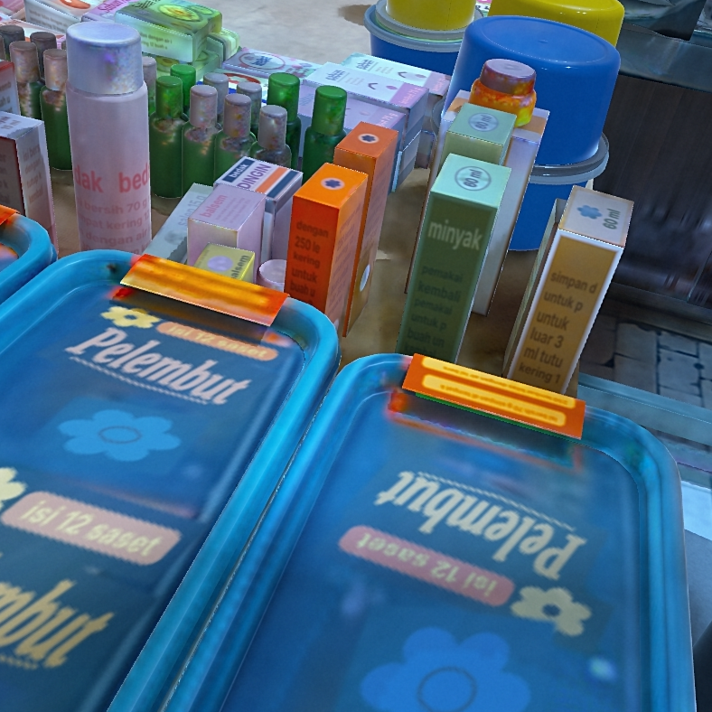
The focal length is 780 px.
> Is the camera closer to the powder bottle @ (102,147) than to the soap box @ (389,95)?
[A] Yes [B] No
A
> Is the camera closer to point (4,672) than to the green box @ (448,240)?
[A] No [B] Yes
B
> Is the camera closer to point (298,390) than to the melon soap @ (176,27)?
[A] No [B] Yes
B
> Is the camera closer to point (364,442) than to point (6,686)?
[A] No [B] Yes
A
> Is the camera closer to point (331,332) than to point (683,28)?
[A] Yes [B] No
A
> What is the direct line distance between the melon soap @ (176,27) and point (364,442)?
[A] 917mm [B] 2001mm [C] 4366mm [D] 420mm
D
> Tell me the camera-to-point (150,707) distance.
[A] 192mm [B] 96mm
A
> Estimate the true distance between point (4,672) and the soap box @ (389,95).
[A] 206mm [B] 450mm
B
